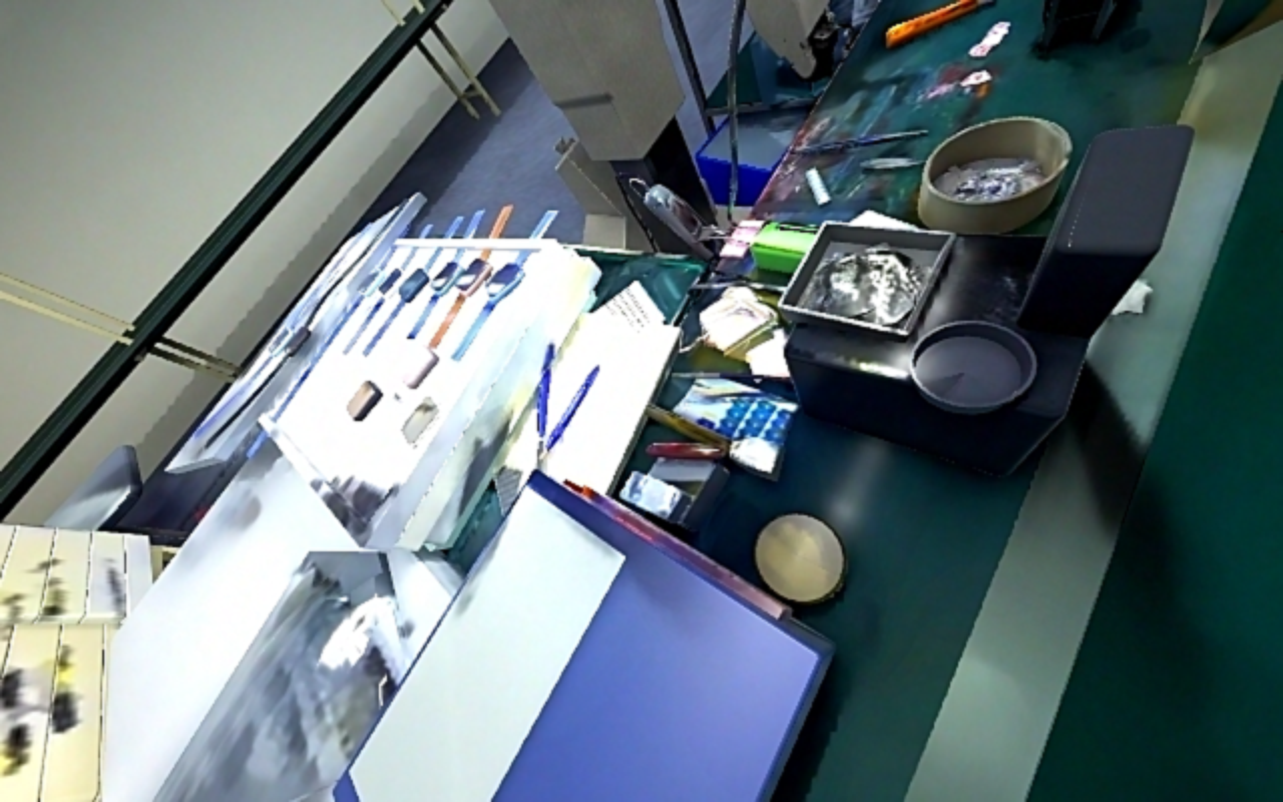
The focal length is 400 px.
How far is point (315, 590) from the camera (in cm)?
41.3
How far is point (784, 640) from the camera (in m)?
0.187
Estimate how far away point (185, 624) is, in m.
0.555
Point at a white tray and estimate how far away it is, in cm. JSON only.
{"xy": [391, 476], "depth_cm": 39.0}
